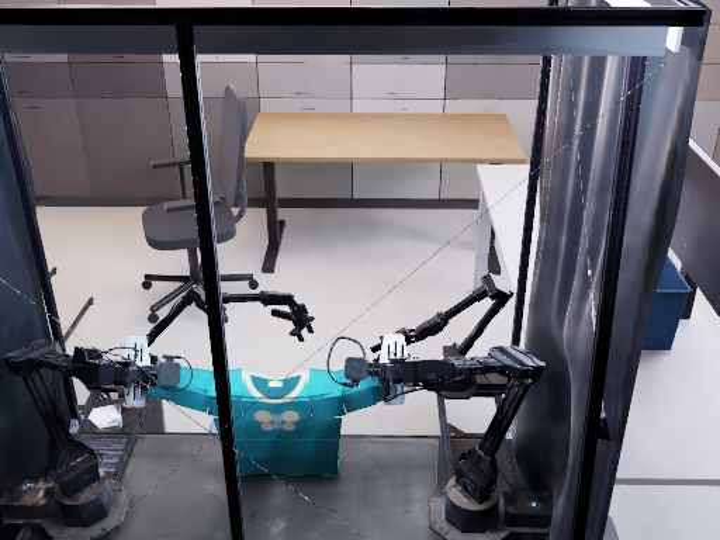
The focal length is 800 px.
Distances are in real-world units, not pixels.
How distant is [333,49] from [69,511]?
54.39 inches

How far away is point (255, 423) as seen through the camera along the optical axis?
1.919 m

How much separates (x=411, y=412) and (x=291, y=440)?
158.8 cm

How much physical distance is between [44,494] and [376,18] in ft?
4.938

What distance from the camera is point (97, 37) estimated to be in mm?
966

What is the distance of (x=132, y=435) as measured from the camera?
2.194 meters

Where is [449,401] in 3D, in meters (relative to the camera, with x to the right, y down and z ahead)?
(0.398, 0.586, 3.549)

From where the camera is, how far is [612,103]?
4.249 feet

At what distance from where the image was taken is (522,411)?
2.032 metres

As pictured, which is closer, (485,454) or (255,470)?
(485,454)

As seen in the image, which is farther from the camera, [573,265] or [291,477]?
[291,477]

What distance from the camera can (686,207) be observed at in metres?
2.705

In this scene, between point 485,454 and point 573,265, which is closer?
point 573,265

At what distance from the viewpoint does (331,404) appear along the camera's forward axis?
187.5 cm

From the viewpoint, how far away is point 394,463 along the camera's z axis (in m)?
2.113

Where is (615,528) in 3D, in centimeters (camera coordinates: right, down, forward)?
(93.1, 94.1, 290.4)

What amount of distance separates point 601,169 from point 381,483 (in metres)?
1.060

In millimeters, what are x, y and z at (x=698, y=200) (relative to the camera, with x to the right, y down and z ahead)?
(1109, -228, 2611)

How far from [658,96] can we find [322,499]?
4.318 ft

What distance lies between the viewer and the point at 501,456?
213.8cm

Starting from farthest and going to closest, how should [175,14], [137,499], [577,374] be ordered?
[137,499]
[577,374]
[175,14]

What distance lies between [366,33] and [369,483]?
137.4 cm

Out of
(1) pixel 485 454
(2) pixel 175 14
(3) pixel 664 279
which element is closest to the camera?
(2) pixel 175 14
